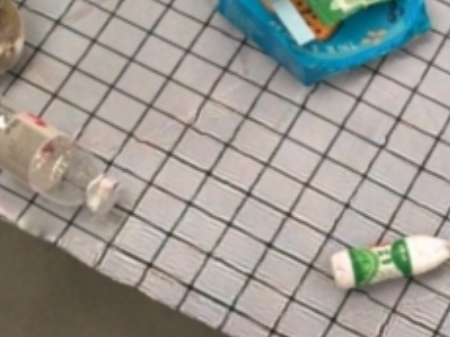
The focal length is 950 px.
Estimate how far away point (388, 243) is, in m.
0.929
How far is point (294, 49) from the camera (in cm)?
97.1
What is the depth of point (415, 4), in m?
0.996
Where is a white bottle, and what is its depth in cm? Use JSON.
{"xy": [390, 259], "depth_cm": 91.8}
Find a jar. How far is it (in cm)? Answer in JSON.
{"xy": [6, 42], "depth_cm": 96.1}
